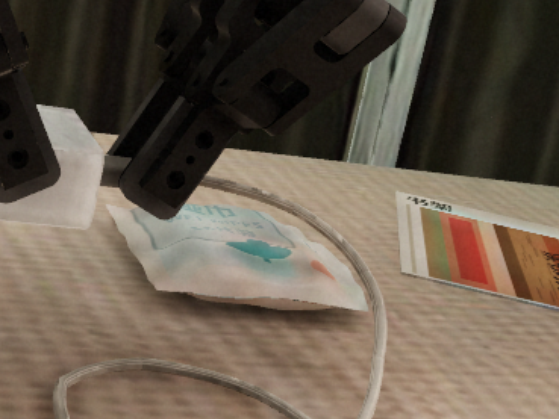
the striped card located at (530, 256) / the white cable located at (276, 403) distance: 268 millimeters
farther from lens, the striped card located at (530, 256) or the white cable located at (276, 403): the striped card
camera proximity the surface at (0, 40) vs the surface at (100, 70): the surface at (0, 40)
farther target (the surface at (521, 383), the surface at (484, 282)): the surface at (484, 282)
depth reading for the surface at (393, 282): 580 millimeters
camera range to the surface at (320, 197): 684 millimeters
